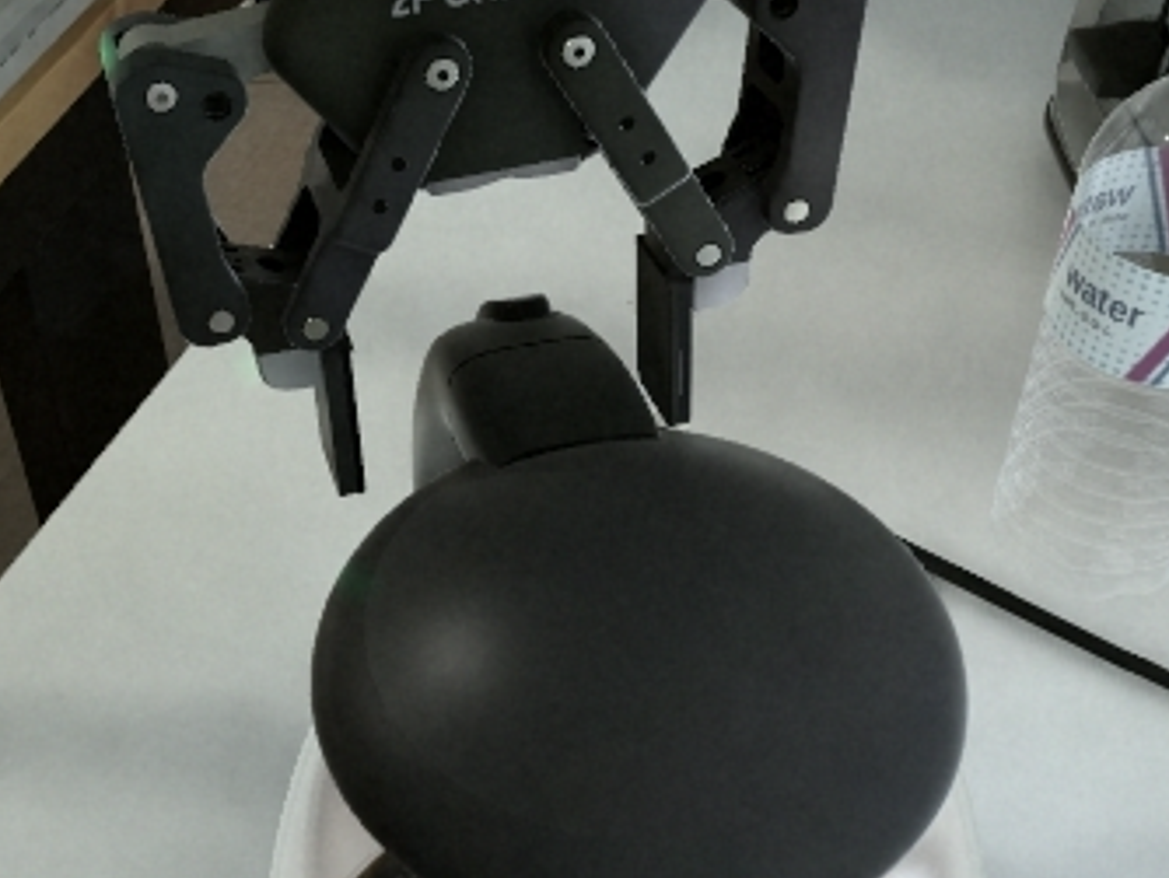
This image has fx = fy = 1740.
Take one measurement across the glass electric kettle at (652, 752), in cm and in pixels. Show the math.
Physical size ≈ 11.8 cm
Edges: (301, 752), (965, 752)
Size in pixels = 965 − 301 = 664 px
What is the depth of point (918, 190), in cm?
72.6
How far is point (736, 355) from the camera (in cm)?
66.0
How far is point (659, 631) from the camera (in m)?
0.281
